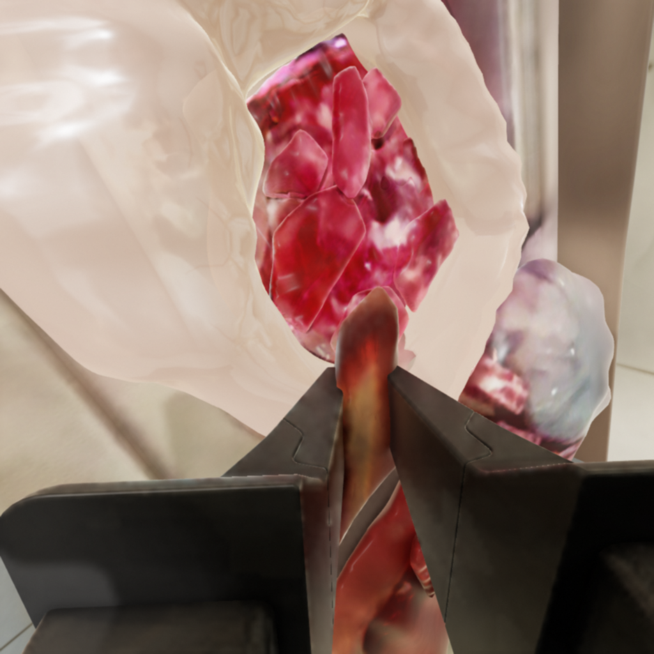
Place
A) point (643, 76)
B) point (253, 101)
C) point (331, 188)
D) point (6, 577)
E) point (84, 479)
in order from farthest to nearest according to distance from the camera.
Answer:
point (6, 577) → point (643, 76) → point (331, 188) → point (253, 101) → point (84, 479)

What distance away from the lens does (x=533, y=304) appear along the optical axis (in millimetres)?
335

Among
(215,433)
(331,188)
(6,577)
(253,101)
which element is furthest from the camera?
(6,577)

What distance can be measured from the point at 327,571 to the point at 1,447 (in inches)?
6.11

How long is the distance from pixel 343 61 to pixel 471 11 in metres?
0.118

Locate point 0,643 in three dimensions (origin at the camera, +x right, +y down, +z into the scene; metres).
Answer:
(-0.513, 0.497, 0.627)

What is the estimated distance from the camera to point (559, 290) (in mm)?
341

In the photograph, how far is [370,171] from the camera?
31.7 cm

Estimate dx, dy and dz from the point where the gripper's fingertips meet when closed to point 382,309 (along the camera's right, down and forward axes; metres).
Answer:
(0.007, -0.021, 0.000)

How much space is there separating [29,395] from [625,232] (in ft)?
1.590

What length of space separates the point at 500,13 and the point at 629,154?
16.8cm

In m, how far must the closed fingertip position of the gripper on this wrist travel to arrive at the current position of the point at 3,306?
0.132

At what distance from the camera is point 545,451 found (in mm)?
61

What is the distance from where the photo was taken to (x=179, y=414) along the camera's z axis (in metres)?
0.207

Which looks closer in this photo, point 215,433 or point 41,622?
point 41,622

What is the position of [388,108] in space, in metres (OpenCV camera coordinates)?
(0.044, -0.156, 0.286)

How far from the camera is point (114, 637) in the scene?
1.50 inches

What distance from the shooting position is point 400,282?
31.9cm

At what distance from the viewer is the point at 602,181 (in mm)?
379

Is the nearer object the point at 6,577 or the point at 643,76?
the point at 643,76

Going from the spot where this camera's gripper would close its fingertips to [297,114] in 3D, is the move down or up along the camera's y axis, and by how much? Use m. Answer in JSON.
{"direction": "up", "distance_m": 0.162}

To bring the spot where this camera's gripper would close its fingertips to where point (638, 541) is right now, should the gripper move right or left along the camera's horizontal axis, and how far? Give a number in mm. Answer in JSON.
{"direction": "right", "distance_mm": 22}

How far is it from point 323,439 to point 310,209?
232 mm

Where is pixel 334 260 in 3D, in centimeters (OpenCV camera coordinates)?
(0.6, -4.8, 28.9)

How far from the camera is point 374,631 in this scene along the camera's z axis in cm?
31.4

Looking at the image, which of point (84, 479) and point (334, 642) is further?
point (334, 642)

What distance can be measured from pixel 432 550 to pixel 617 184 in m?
0.425
